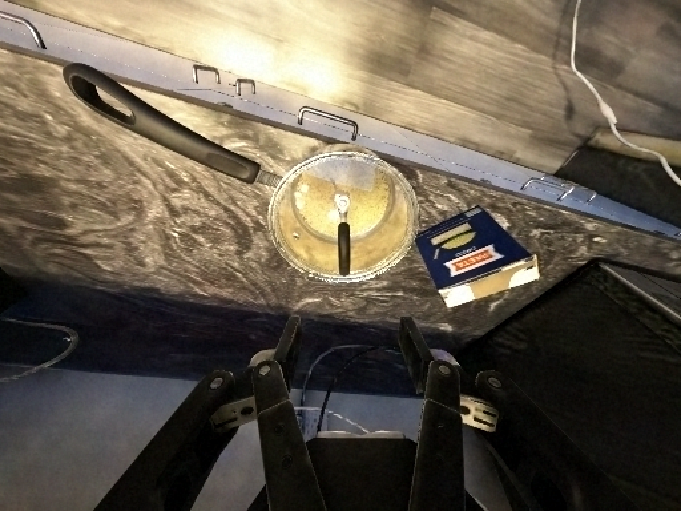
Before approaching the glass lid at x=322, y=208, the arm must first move 3 centimetres to the left and 7 centimetres up.
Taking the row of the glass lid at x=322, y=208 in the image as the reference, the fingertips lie below it.
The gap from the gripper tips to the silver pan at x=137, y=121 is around 21 centimetres.
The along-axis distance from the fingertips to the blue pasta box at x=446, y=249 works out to 17 centimetres.
